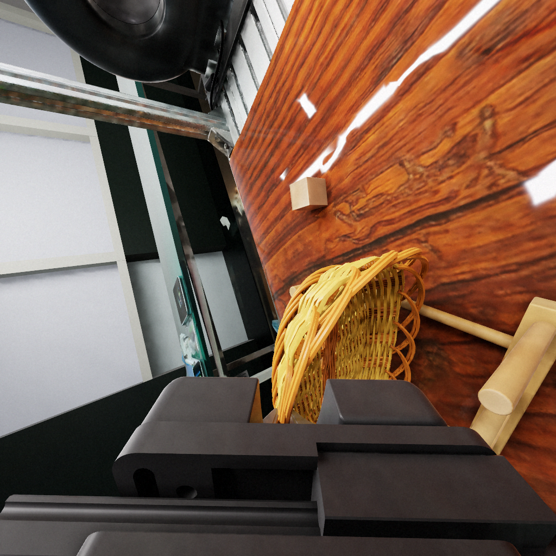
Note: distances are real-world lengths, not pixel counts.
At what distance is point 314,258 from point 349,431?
0.259 meters

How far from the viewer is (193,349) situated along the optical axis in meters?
1.062

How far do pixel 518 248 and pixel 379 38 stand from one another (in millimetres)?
195

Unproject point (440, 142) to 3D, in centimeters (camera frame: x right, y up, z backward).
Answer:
(11.8, 9.9, -15.9)

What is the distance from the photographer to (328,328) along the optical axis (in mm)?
93

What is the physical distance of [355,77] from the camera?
20.1 cm

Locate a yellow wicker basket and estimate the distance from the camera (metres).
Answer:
(313, 329), 0.101 metres

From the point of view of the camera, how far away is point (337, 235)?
0.249 metres

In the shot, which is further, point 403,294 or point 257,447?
point 403,294

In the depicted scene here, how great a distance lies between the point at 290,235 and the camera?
1.044 feet

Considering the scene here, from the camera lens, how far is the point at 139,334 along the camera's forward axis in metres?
1.639

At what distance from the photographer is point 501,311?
149mm

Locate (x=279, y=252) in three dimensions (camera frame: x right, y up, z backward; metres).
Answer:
(0.002, 0.041, -0.346)

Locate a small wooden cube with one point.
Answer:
(311, 196)

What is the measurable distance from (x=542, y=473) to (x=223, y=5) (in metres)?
0.609

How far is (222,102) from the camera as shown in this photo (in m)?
0.412

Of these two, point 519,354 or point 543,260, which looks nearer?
point 519,354

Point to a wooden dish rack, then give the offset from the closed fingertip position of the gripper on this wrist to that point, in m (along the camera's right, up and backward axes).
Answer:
(513,385), offset (0.082, 0.050, 0.063)

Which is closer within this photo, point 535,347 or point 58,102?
point 535,347

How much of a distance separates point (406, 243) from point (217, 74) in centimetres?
41.7
